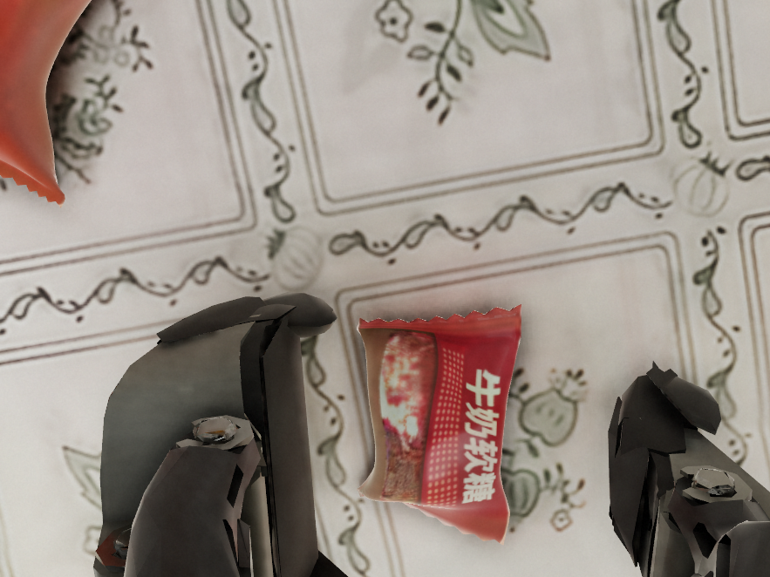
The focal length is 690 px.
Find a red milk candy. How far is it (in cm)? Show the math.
Location: (425, 404)
Opposite edges: (372, 424), (504, 424)
Size in pixels = 504 - 372 = 132 px
Real size ≈ 2.7 cm
Distance from the camera = focal length * real size / size in pixels = 690 * 2.7 / 132 = 14.1 cm
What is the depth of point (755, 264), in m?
0.148
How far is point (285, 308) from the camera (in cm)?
10.8
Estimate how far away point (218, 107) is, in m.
0.145
